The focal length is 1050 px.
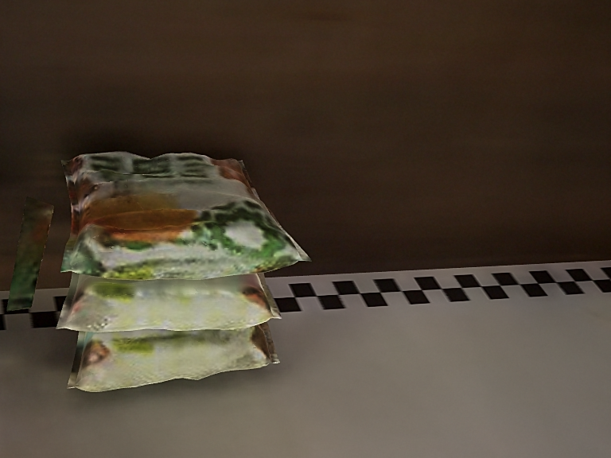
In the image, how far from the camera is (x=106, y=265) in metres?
0.464

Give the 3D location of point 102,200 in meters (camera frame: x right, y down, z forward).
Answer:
(-0.096, -0.013, 0.495)

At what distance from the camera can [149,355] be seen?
1.658ft

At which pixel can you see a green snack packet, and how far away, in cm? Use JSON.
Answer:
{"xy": [122, 231], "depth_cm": 46.9}

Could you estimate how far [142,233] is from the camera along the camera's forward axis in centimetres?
47.3

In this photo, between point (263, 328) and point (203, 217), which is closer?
point (203, 217)

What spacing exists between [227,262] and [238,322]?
3.7 centimetres

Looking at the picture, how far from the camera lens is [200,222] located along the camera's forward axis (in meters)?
0.485

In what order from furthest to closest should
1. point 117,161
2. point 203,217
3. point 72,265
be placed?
1. point 117,161
2. point 203,217
3. point 72,265

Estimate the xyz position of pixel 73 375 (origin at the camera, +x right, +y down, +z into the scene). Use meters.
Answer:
(-0.110, 0.070, 0.496)

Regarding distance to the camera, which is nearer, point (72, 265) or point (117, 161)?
point (72, 265)

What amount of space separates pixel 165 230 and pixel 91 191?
0.156 feet

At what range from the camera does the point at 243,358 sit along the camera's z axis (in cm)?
52.6

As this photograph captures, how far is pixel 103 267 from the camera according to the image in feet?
1.524

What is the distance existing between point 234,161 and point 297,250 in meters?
0.075

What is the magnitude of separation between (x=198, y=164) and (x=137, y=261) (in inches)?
3.20

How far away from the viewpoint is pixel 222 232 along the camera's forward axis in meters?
0.486

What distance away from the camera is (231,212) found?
0.497 meters
